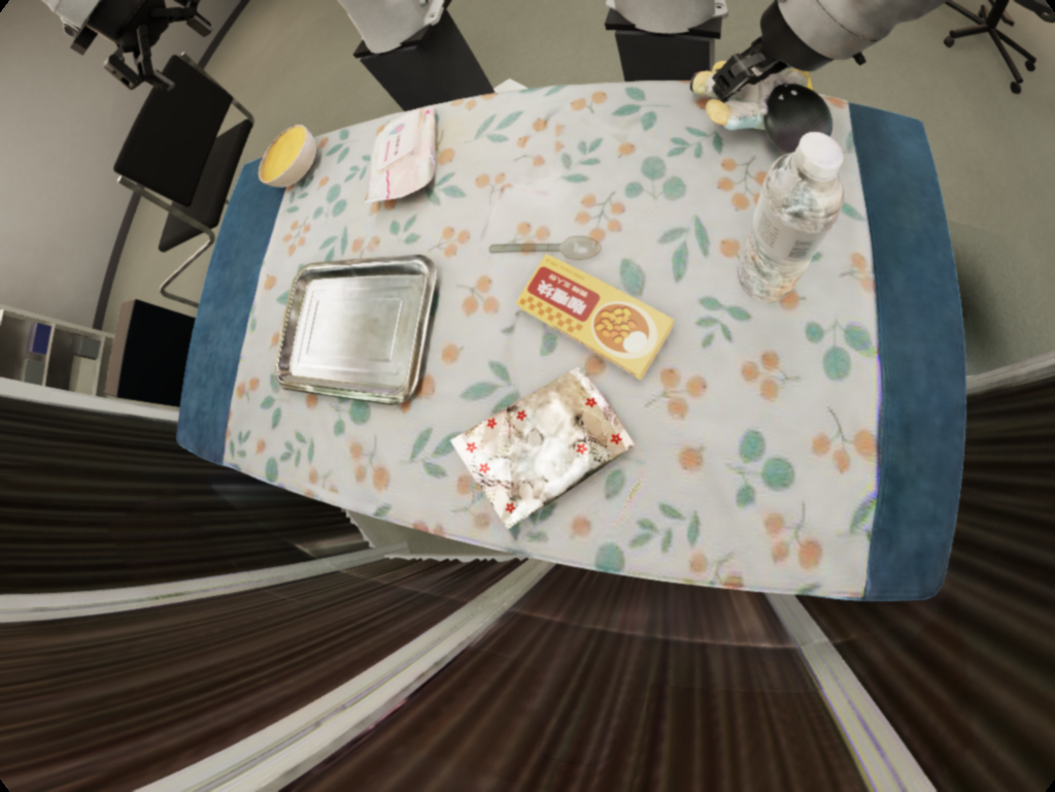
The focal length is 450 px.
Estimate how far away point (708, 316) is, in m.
0.419
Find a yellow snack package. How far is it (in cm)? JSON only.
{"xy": [588, 308], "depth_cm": 43.6}
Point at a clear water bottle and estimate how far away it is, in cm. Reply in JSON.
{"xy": [776, 239], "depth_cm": 28.6}
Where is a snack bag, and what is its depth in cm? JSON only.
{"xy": [552, 461], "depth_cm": 41.8}
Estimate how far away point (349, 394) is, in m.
0.519
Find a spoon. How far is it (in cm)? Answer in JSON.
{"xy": [568, 250], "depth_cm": 47.3}
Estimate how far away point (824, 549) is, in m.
0.352
